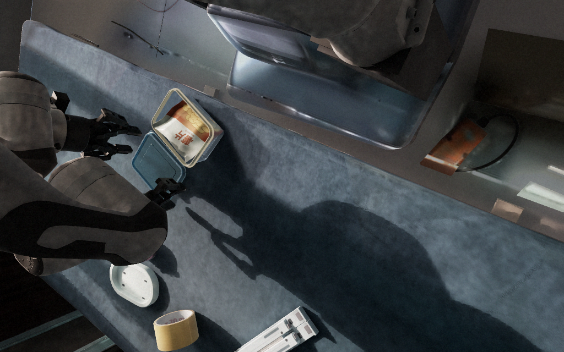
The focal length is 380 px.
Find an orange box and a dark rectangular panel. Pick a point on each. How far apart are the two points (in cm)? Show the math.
Orange box: at (459, 148), depth ≈ 119.3 cm
Dark rectangular panel: at (536, 69), depth ≈ 111.4 cm
Offset across the image ≈ 29.8 cm
Depth offset = 119.3 - 111.4 = 7.9 cm
Distance = √(offset across the image² + depth offset²) = √(29.8² + 7.9²) = 30.8 cm
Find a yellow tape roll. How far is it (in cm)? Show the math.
Location: (176, 335)
Opposite edges: (155, 334), (197, 326)
Span in pixels = √((197 - 155)² + (334 - 326)²) = 43 px
True span ≈ 8.8 cm
Distance = focal length · true span / span in pixels = 380 · 8.8 / 43 = 77.8 cm
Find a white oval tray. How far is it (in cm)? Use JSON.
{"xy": [134, 281], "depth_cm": 94.5}
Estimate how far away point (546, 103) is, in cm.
111.0
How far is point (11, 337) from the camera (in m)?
1.34
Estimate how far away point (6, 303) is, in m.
1.31
